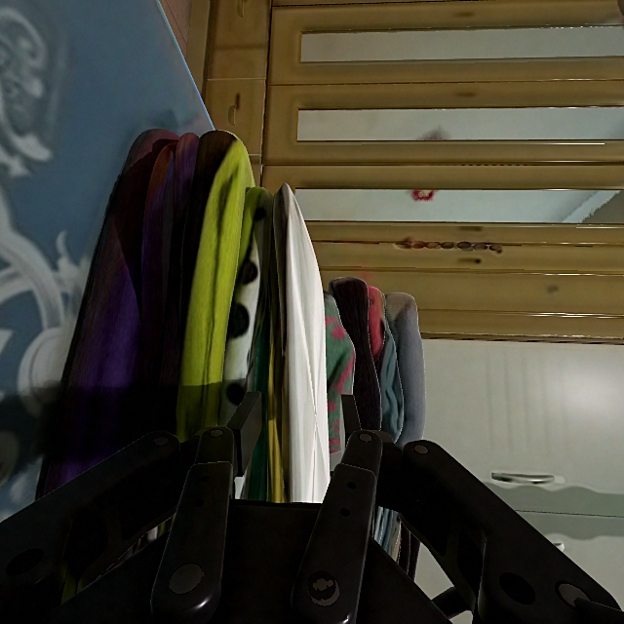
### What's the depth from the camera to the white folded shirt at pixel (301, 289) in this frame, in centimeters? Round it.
about 23 cm

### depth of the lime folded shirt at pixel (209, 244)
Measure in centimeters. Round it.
about 18 cm

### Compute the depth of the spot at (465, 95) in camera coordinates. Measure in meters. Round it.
about 1.06 m

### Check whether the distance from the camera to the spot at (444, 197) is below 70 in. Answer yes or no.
yes

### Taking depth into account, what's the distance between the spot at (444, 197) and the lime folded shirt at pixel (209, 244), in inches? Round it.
about 41 in

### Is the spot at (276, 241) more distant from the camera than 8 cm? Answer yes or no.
yes

